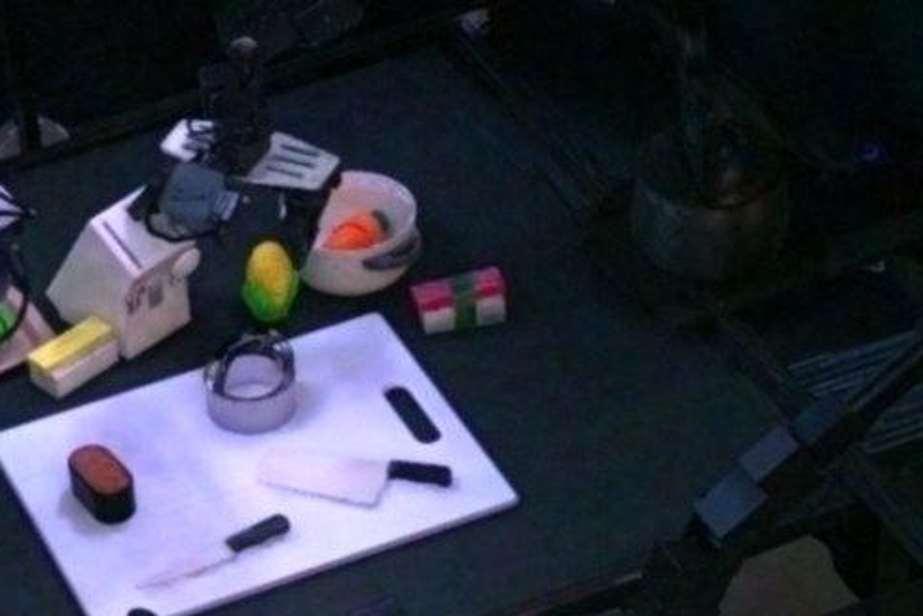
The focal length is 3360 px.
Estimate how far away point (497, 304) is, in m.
2.865
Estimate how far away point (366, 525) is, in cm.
269.2
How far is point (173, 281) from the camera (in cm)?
286.9
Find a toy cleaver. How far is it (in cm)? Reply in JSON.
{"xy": [347, 474], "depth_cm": 273.3}
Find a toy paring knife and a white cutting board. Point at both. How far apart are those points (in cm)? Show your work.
Toy paring knife: at (190, 565), depth ≈ 267.0 cm
White cutting board: at (179, 438), depth ≈ 279.4 cm
Gap in the image plane ≈ 10.5 cm
Depth gap = 279.4 - 267.0 = 12.4 cm
Straight-line distance = √(gap in the image plane² + depth gap²) = √(10.5² + 12.4²) = 16.2 cm
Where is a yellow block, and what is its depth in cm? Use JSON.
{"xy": [84, 338], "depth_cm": 286.1}
